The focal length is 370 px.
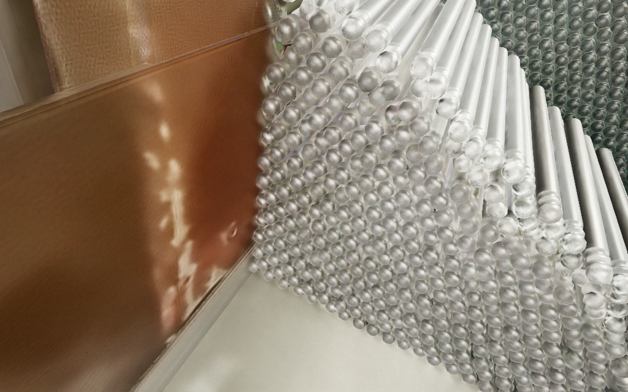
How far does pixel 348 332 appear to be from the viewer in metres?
0.25

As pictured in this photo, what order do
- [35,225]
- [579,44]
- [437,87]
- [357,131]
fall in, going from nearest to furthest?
[35,225], [437,87], [357,131], [579,44]

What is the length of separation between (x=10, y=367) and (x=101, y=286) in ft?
0.10

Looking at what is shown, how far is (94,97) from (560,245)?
0.655 feet

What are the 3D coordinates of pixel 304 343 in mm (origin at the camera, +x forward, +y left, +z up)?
(235, 6, -94)

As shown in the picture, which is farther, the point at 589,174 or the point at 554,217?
the point at 589,174

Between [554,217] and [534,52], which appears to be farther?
[534,52]

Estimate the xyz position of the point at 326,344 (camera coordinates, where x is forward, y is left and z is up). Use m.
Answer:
(0.238, -0.008, -0.096)

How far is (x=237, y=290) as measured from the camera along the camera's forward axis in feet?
0.81

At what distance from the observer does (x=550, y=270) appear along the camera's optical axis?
0.571 feet

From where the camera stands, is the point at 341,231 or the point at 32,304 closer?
the point at 32,304

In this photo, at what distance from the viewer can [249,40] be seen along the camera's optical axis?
0.499 feet

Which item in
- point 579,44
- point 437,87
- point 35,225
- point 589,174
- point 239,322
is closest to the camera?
point 35,225

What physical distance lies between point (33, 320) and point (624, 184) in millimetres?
403

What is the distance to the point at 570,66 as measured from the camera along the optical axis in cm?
28.1

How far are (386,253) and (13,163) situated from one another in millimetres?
172

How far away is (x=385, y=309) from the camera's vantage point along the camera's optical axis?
235mm

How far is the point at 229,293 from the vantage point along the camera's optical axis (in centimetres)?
23.6

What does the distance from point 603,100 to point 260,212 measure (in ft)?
0.89

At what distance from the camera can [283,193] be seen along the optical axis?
0.690ft

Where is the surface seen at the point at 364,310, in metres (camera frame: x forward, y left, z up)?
(0.235, -0.032, -0.073)

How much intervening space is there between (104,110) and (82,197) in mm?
25

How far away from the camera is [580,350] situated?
20.2cm
